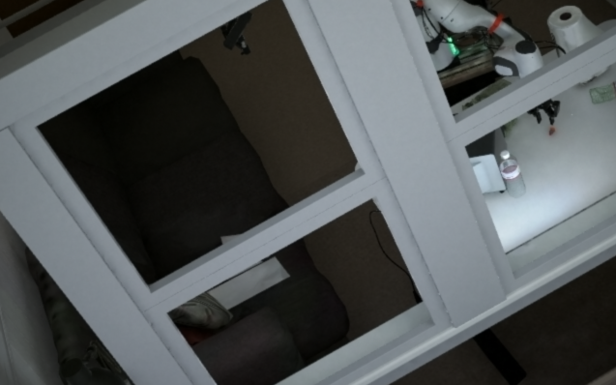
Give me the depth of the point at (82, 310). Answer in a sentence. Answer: The picture puts the point at (82, 310) at a depth of 10.6ft.
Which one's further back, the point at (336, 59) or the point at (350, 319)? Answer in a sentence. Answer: From the camera's viewpoint, the farther of the point at (336, 59) and the point at (350, 319) is the point at (350, 319).
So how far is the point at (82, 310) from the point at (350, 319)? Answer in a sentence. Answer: Between the point at (82, 310) and the point at (350, 319), the distance is 6.5ft.
